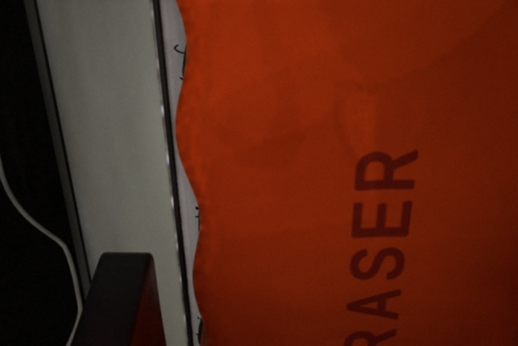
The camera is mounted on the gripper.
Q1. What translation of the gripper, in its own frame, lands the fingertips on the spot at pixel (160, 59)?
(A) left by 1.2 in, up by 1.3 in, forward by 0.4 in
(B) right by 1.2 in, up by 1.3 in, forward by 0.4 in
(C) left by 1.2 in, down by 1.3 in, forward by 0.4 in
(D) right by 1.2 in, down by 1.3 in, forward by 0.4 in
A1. (A) left by 1.2 in, up by 1.3 in, forward by 0.4 in

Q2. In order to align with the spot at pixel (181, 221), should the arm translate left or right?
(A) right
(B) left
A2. (B) left

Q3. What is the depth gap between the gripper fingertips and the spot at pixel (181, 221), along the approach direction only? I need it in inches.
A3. 0.4 in.

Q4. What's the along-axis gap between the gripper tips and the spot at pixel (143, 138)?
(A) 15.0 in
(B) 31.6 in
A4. (A) 15.0 in

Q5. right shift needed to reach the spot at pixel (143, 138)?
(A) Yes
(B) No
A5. (B) No

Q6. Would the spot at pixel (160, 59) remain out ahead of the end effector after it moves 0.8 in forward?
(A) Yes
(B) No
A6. (B) No

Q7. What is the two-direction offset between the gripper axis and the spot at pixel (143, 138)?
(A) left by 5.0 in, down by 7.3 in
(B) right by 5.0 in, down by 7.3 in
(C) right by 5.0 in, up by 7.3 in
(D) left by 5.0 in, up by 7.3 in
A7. (A) left by 5.0 in, down by 7.3 in

